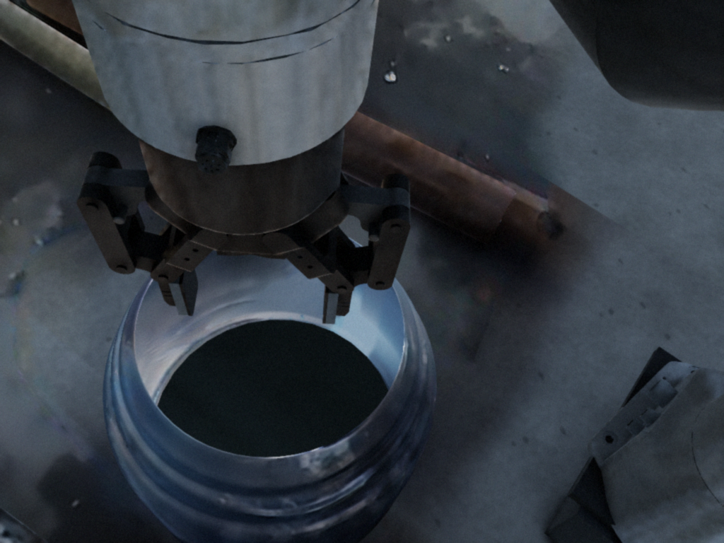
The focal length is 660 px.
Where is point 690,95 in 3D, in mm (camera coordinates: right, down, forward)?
(65, -35, 132)

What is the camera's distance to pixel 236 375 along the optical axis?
0.62 m

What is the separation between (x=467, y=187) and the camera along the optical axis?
85.9cm

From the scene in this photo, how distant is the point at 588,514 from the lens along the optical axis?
635 mm

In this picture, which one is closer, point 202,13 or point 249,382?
point 202,13

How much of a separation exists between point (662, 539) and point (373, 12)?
56.1cm

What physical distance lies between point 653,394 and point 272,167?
55.5 cm

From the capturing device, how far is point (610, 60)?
0.13 meters

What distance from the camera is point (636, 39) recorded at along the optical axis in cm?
12.1

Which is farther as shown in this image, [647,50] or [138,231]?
[138,231]

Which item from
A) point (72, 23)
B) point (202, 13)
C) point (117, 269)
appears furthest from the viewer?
point (72, 23)

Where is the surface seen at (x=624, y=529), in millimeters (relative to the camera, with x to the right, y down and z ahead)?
(243, 239, 611)

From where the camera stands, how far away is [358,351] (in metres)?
0.65

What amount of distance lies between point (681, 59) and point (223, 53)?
0.10 m

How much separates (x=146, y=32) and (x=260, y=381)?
1.609ft

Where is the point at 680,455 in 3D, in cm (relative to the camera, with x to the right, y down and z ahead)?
(26.0, 15.0, 53.9)

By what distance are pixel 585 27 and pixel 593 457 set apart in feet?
1.97

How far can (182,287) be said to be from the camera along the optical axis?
1.072 ft

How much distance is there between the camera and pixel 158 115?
184mm

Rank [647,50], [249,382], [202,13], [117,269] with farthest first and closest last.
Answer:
1. [249,382]
2. [117,269]
3. [202,13]
4. [647,50]

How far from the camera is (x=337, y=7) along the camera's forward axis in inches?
6.53

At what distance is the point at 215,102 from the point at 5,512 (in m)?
0.61

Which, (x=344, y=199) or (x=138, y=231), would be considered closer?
(x=344, y=199)
